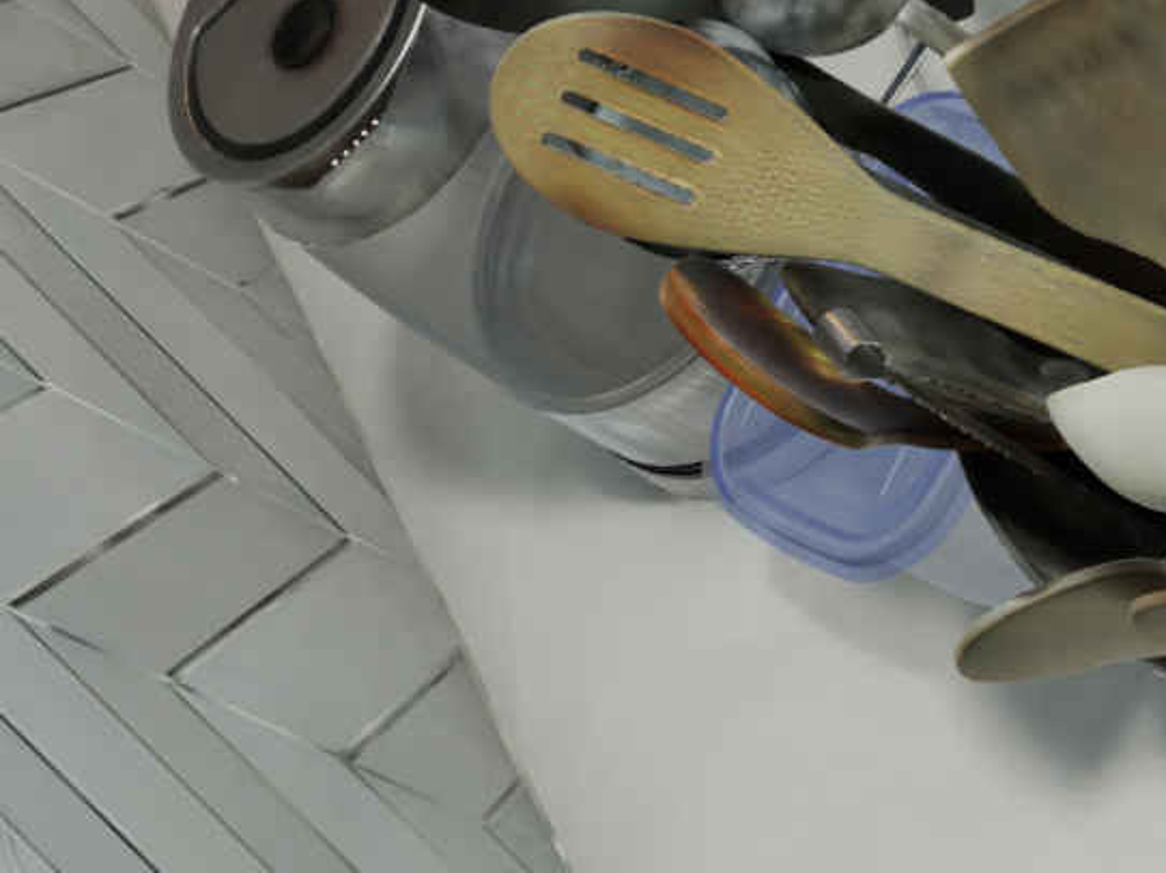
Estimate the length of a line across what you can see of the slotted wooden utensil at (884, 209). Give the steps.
True span ≈ 18.8 cm
Endpoints: (492, 79), (1114, 286)
Span in the image = √((1114 - 492)² + (286 - 79)²) = 656 px
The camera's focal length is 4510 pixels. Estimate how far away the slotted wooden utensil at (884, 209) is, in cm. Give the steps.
Depth = focal length × true span / span in the image = 4510 × 18.8 / 656 = 129.2 cm
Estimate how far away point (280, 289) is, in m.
1.782
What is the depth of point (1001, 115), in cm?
115.2
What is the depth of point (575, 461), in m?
1.644
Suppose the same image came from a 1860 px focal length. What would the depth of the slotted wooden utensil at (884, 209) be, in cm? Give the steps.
Depth = focal length × true span / span in the image = 1860 × 18.8 / 656 = 53.3 cm
